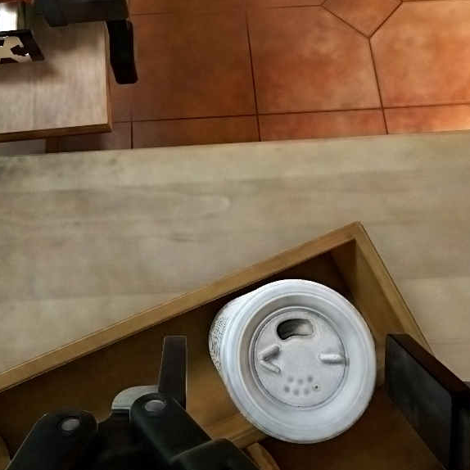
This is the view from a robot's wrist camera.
To get the point at x=46, y=114 straight ahead of the gripper, up or down in its camera view?
Answer:
up
Where is the point at x=282, y=453 vertically relative to where my hand is pointing, in the wrist camera image, in centimeters? Roughly is fine. Spell it out.
Answer:
nine centimetres down
Where is the point at x=46, y=114 left-right relative to the gripper fingers, and how far, in centimeters? Roughly is fine. Spell it out.
Answer:
fourteen centimetres to the left
what sideways move puts the gripper in line with the point at x=282, y=453, in centimeters? Roughly is fine. Spell it out.
Answer:
two centimetres to the right
Give the along-axis distance from the fingertip plane to the point at x=46, y=114. Use centimeters. Roughly is fine. Spell it out.
Answer:
twenty-one centimetres
